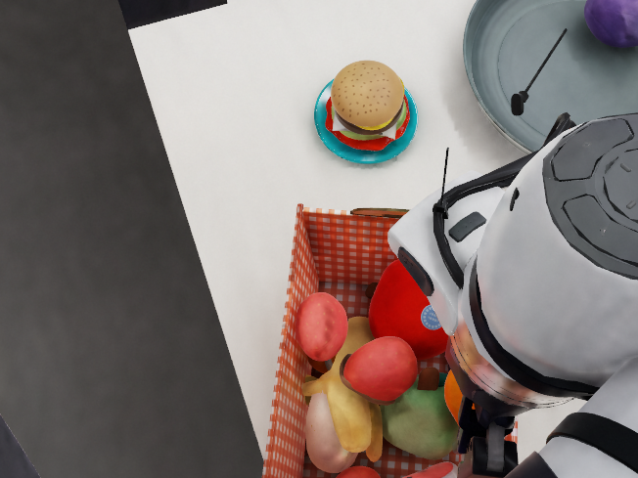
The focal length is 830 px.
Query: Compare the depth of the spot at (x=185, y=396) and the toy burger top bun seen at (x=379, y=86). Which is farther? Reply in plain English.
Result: Ranking the spot at (x=185, y=396) and the toy burger top bun seen at (x=379, y=86) by depth, the farther comes out as the spot at (x=185, y=396).
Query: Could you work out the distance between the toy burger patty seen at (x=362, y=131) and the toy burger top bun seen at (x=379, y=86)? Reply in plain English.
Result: The toy burger patty seen at (x=362, y=131) and the toy burger top bun seen at (x=379, y=86) sit about 44 mm from each other.
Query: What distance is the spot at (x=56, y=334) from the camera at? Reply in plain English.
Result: The depth at the spot at (x=56, y=334) is 1498 mm.
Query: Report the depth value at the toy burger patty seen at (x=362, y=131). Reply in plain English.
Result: The z-distance from the camera to the toy burger patty seen at (x=362, y=131) is 746 mm.
